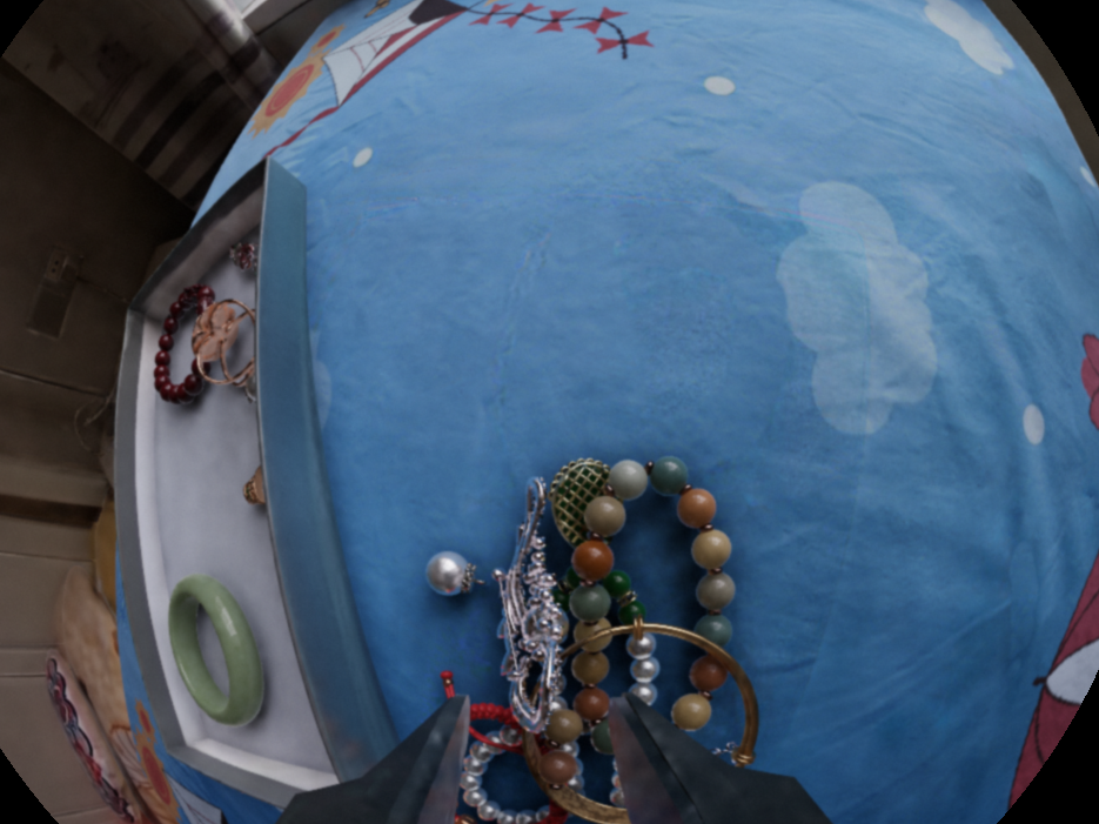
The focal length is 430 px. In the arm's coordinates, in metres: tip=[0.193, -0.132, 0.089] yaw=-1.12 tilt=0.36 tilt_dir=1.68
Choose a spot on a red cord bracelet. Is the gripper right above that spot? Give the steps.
Red cord bracelet: at (548, 823)
Going straight down, the gripper lands at: (589, 638)
Offset right in the image ~ -0.011 m
Offset up in the image ~ -0.070 m
Image right, in the arm's axes = (cos(yaw), sin(yaw)) = (cos(-1.12), sin(-1.12)) = (0.436, -0.900)
Image up, in the arm's axes = (-sin(yaw), cos(yaw)) = (0.900, 0.436)
Move = offset right * image right + offset up * image up = -0.011 * (0.436, -0.900) + (-0.070) * (0.900, 0.436) = (-0.068, -0.021) m
Goal = tip + move = (0.193, -0.132) + (-0.068, -0.021) = (0.125, -0.153) m
Distance to move = sqrt((-0.068)**2 + (-0.021)**2) = 0.071 m
Lined up (within 0.02 m)? 0.071 >= 0.02, so no
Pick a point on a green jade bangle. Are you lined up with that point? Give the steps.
Green jade bangle: at (242, 658)
Going straight down, the gripper lands at: (589, 638)
Offset right in the image ~ -0.148 m
Offset up in the image ~ -0.044 m
Image right, in the arm's axes = (cos(yaw), sin(yaw)) = (cos(-1.12), sin(-1.12)) = (0.436, -0.900)
Image up, in the arm's axes = (-sin(yaw), cos(yaw)) = (0.900, 0.436)
Move = offset right * image right + offset up * image up = -0.148 * (0.436, -0.900) + (-0.044) * (0.900, 0.436) = (-0.104, 0.114) m
Goal = tip + move = (0.193, -0.132) + (-0.104, 0.114) = (0.089, -0.018) m
Distance to move = sqrt((-0.104)**2 + 0.114**2) = 0.154 m
Lined up (within 0.02 m)? 0.154 >= 0.02, so no
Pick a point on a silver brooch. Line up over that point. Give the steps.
Silver brooch: at (541, 623)
Going straight down, the gripper lands at: (589, 638)
Offset right in the image ~ -0.010 m
Offset up in the image ~ 0.005 m
Image right, in the arm's axes = (cos(yaw), sin(yaw)) = (cos(-1.12), sin(-1.12)) = (0.436, -0.900)
Image up, in the arm's axes = (-sin(yaw), cos(yaw)) = (0.900, 0.436)
Move = offset right * image right + offset up * image up = -0.010 * (0.436, -0.900) + 0.005 * (0.900, 0.436) = (0.000, 0.011) m
Goal = tip + move = (0.193, -0.132) + (0.000, 0.011) = (0.193, -0.121) m
Distance to move = sqrt(0.000**2 + 0.011**2) = 0.011 m
Lined up already (within 0.02 m)? 0.011 < 0.02, so yes
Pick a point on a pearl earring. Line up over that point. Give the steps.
Pearl earring: at (451, 570)
Going straight down, the gripper lands at: (589, 638)
Offset right in the image ~ -0.041 m
Offset up in the image ~ 0.013 m
Image right, in the arm's axes = (cos(yaw), sin(yaw)) = (cos(-1.12), sin(-1.12)) = (0.436, -0.900)
Image up, in the arm's axes = (-sin(yaw), cos(yaw)) = (0.900, 0.436)
Move = offset right * image right + offset up * image up = -0.041 * (0.436, -0.900) + 0.013 * (0.900, 0.436) = (-0.006, 0.043) m
Goal = tip + move = (0.193, -0.132) + (-0.006, 0.043) = (0.187, -0.089) m
Distance to move = sqrt((-0.006)**2 + 0.043**2) = 0.043 m
Lined up already (within 0.02 m)? 0.043 >= 0.02, so no
